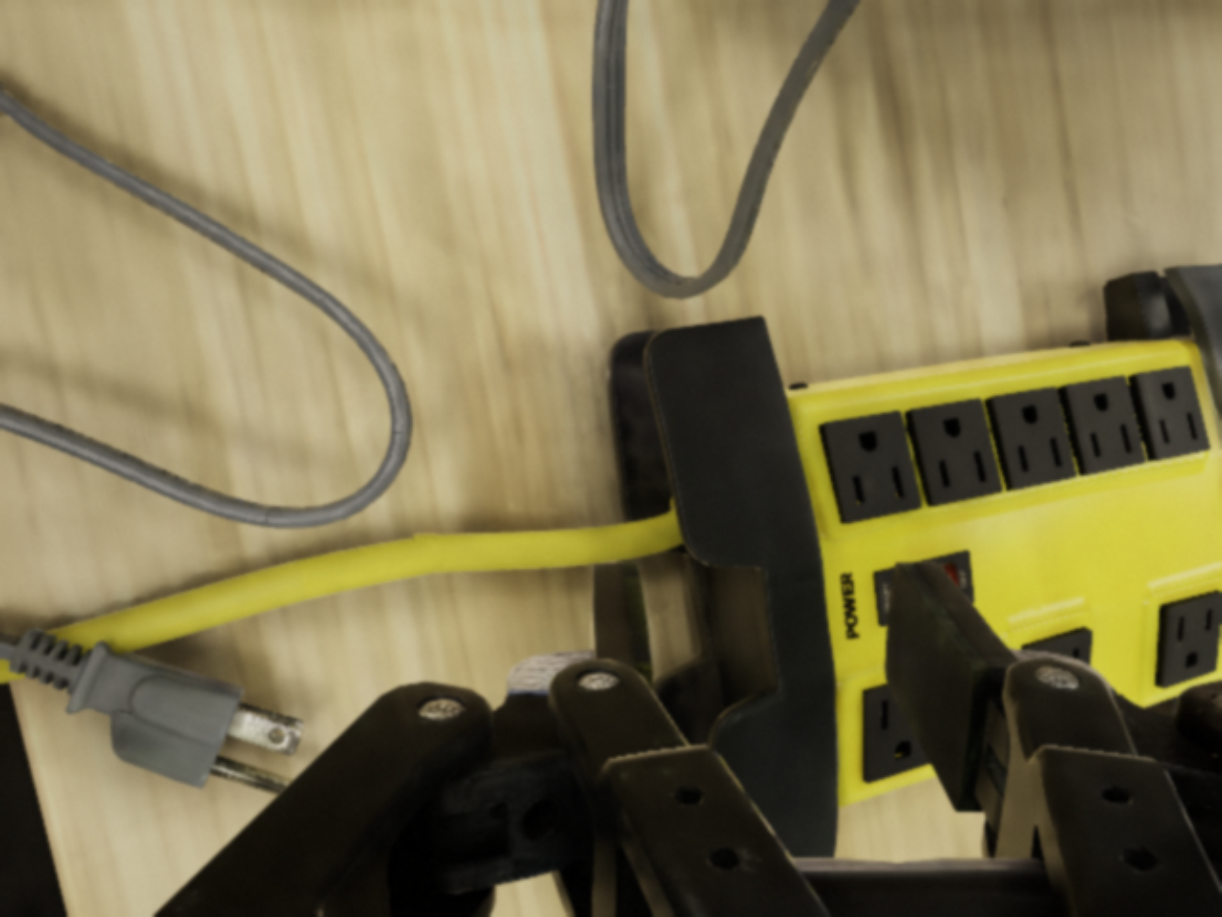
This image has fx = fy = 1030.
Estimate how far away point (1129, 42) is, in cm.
37.8
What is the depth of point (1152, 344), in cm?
33.1
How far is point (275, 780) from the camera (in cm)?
24.9
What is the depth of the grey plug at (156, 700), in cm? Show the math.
Actual span ≈ 2.4 cm
Edge pixels: (135, 765), (169, 664)
Span in the image = √((169 - 135)² + (765 - 664)²) = 107 px
Distance = focal length × actual span / span in the image = 1030 × 2.4 / 107 = 23.1 cm
